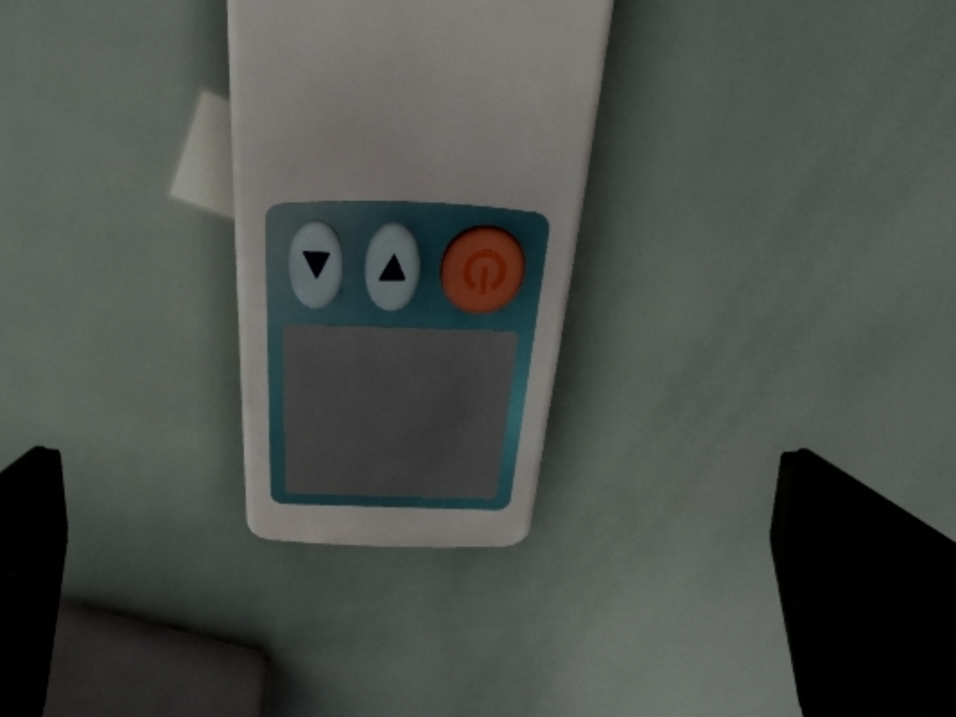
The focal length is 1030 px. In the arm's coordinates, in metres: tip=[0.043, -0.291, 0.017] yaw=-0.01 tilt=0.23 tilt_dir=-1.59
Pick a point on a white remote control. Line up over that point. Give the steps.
White remote control: at (451, 171)
Where the gripper would land: (404, 305)
Offset right in the image ~ 0.007 m
Offset up in the image ~ 0.023 m
Image right, in the arm's axes = (cos(yaw), sin(yaw)) = (cos(-0.01), sin(-0.01)) = (1.000, -0.010)
Image up, in the arm's axes = (-sin(yaw), cos(yaw)) = (0.010, 1.000)
Move = offset right * image right + offset up * image up = 0.007 * (1.000, -0.010) + 0.023 * (0.010, 1.000) = (0.007, 0.023) m
Target = tip + move = (0.043, -0.291) + (0.007, 0.023) = (0.050, -0.268) m
Distance to move = sqrt(0.007**2 + 0.023**2) = 0.024 m
Lined up before moving (within 0.02 m)? 0.024 >= 0.02, so no
